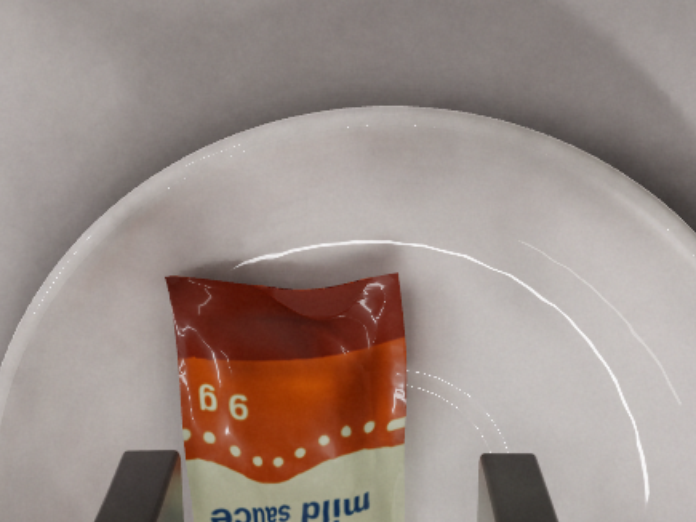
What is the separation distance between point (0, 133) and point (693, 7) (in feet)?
0.346

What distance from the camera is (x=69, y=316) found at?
0.208 metres

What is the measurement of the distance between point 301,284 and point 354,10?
0.136 ft

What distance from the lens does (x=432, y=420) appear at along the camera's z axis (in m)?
0.223

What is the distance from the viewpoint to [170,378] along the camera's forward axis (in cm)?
22.1

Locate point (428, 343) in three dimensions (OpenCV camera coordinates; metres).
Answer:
(0.012, 0.013, 0.219)

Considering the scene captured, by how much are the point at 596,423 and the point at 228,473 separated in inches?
2.26

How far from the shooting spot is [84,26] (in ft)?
0.706

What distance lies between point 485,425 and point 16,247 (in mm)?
77

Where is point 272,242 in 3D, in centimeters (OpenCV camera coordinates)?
(-1.1, -0.3, 21.5)

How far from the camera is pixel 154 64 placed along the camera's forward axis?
21.7cm

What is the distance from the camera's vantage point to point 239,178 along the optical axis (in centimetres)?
20.4

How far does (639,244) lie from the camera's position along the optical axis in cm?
20.6

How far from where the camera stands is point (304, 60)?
21.6cm

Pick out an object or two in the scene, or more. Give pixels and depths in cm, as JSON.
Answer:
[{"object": "red sauce packet", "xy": [328, 391], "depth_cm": 21.2}]
